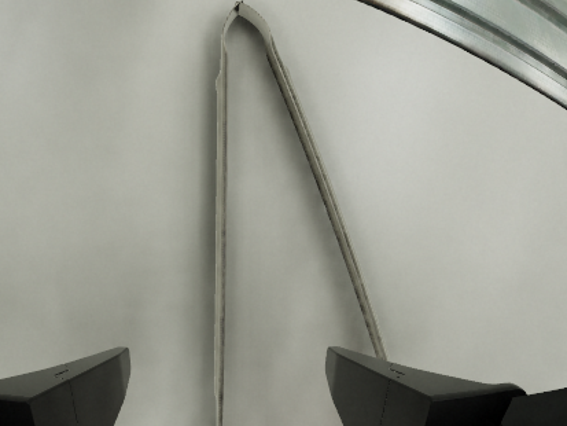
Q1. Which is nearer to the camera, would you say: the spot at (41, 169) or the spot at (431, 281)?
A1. the spot at (41, 169)

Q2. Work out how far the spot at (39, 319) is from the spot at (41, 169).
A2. around 0.082 m

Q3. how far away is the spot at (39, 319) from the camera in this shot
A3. around 0.220 m

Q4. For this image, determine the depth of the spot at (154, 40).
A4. around 0.197 m

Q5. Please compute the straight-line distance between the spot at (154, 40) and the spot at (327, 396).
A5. around 0.209 m

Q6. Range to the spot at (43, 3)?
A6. around 0.185 m

